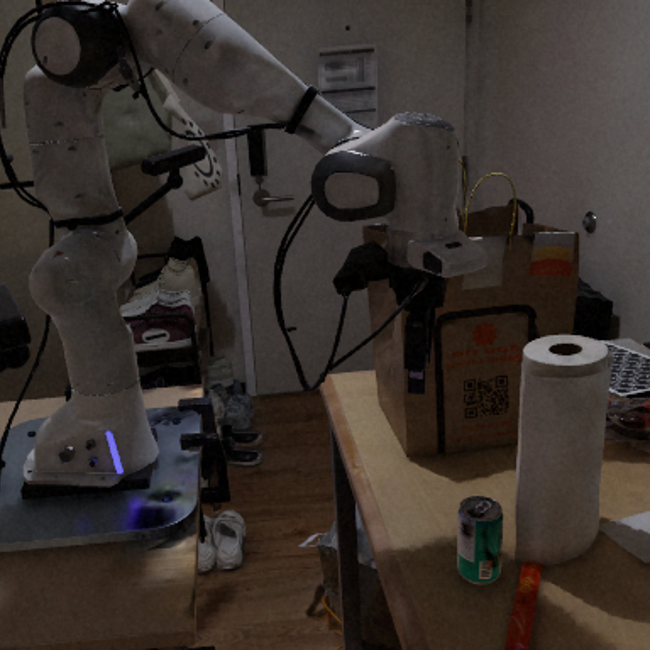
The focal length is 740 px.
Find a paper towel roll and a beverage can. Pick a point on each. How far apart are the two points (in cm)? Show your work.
Paper towel roll: at (576, 417), depth ~ 93.5 cm
Beverage can: at (474, 517), depth ~ 97.6 cm
Difference across the image ~ 17.9 cm
Depth difference = 97.6 - 93.5 = 4.1 cm
Straight-line distance = sqrt(difference across the image**2 + depth difference**2) = sqrt(17.9**2 + 4.1**2) = 18.4 cm
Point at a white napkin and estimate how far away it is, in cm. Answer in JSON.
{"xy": [642, 530], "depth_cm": 106.2}
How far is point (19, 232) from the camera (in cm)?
224.6
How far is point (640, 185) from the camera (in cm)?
196.3
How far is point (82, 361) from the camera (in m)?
1.14
